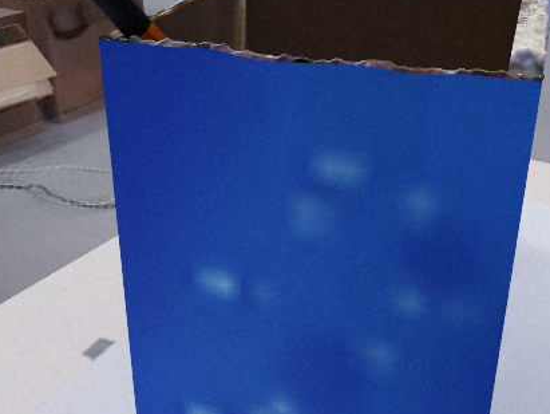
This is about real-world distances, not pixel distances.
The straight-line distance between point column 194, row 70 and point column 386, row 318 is 7.2 cm.
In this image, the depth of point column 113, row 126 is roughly 17.2 cm.
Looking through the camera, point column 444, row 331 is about 16.5 cm away.
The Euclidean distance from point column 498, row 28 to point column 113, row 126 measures 12.5 cm.
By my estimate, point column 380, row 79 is 14.3 cm from the camera.
